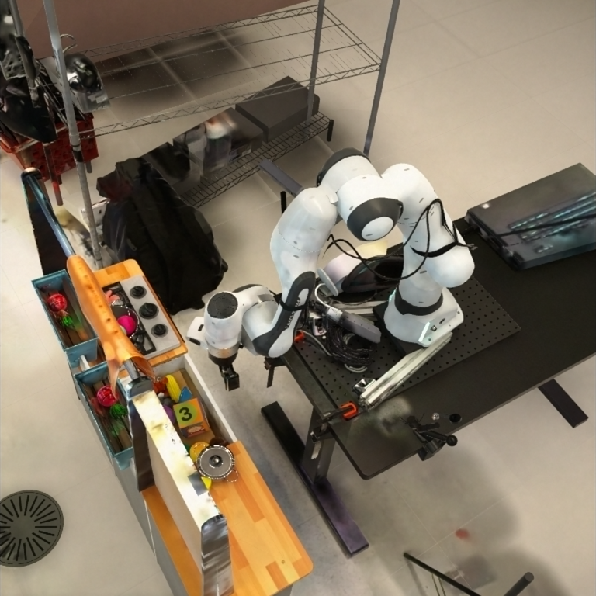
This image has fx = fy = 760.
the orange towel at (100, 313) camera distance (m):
1.6
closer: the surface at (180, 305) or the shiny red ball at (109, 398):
shiny red ball at (109, 398)
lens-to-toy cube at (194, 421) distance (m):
2.1
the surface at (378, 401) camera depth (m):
2.0
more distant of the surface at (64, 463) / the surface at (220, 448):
surface at (64, 463)
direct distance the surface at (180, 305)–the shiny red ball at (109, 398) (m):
1.1
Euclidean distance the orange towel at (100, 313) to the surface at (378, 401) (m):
0.7
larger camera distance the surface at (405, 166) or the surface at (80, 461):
surface at (80, 461)
